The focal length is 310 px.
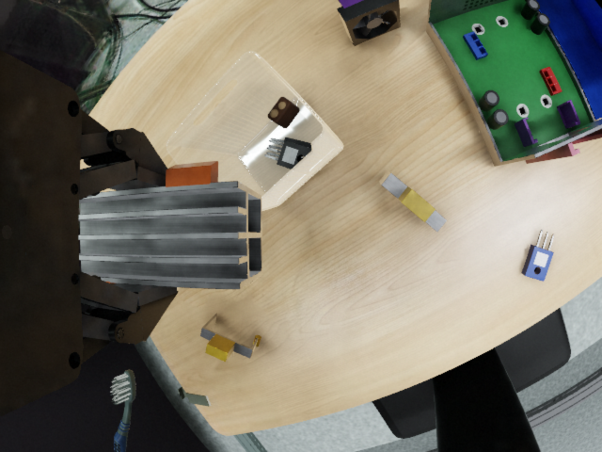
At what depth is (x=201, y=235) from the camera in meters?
0.134

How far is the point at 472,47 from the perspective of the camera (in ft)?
0.758

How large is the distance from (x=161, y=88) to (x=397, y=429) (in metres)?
0.970

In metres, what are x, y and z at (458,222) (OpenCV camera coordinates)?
(0.158, -0.003, 0.281)

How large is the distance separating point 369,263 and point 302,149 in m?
0.135

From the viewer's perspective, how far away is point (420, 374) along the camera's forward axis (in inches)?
12.20

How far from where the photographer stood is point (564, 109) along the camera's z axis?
206 mm

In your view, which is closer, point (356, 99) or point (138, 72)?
point (356, 99)

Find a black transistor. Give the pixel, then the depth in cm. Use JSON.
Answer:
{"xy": [293, 149], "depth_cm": 29.8}

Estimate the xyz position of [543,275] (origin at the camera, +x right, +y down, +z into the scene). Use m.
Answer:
(0.249, 0.051, 0.246)

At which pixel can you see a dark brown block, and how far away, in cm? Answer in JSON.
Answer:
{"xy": [282, 118], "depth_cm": 29.3}

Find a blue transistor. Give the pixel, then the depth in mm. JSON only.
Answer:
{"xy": [534, 253], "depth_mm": 247}

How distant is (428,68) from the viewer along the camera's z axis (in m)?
0.269

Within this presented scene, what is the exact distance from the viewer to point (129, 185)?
5.05 inches

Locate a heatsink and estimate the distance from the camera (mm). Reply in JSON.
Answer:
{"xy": [174, 251], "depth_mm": 149}

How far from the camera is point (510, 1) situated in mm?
210

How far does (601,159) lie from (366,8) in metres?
0.296

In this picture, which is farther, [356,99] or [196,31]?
[196,31]

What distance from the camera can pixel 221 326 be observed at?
385 mm

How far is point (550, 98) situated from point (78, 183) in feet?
1.187

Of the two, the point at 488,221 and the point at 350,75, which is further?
the point at 350,75

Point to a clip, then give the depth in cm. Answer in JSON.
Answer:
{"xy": [433, 219], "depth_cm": 25.6}
